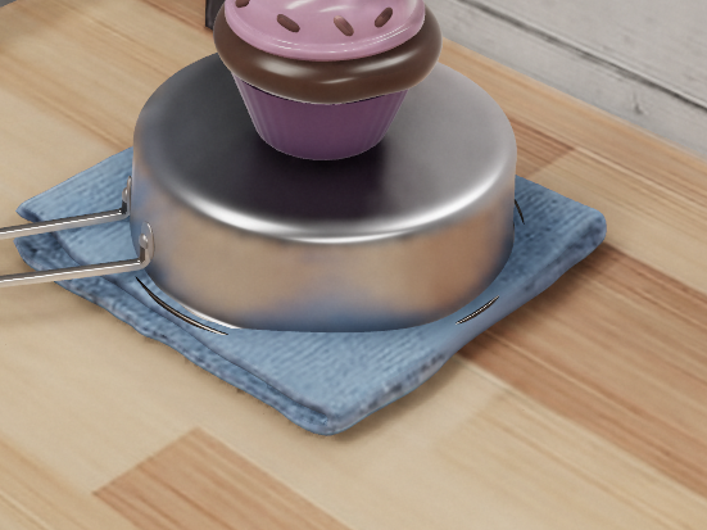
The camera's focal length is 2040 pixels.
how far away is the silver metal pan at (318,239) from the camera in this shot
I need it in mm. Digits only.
443
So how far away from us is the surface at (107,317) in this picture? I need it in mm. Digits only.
474
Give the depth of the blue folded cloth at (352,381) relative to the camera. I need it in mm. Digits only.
443
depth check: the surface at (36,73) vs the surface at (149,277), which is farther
surface at (36,73)
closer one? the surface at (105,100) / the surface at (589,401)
surface at (589,401)
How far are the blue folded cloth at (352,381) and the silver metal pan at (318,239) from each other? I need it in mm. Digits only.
32
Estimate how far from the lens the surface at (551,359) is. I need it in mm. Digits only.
468
